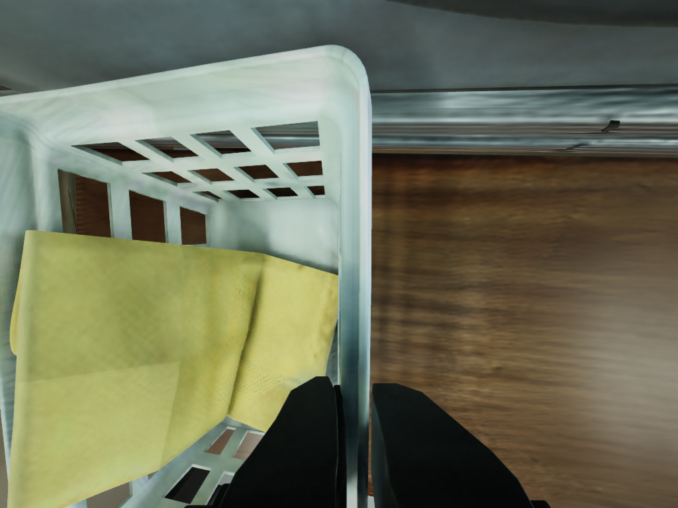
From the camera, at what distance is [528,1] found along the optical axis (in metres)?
0.03

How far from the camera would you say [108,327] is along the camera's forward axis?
0.258ft

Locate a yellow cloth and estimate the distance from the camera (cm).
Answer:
(163, 312), 8.8 cm

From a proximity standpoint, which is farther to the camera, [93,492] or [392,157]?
[392,157]

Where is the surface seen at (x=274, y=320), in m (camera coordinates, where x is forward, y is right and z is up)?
(0.117, -0.025, -0.026)

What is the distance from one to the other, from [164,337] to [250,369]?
41 millimetres

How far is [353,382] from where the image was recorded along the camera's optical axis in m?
0.07

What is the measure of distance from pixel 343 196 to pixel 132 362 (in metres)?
0.07

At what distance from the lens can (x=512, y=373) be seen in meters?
0.14

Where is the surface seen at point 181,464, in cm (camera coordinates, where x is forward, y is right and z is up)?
(12.3, -6.5, -8.7)

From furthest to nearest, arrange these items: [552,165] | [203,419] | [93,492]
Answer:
[552,165] → [203,419] → [93,492]

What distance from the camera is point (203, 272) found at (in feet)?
0.32

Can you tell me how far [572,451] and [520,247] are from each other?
96 millimetres

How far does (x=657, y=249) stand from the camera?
122 millimetres

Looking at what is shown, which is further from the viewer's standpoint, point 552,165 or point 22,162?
point 552,165

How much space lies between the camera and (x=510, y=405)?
137 mm

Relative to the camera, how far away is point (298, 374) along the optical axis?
0.11 meters

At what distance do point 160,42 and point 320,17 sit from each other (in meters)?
0.04
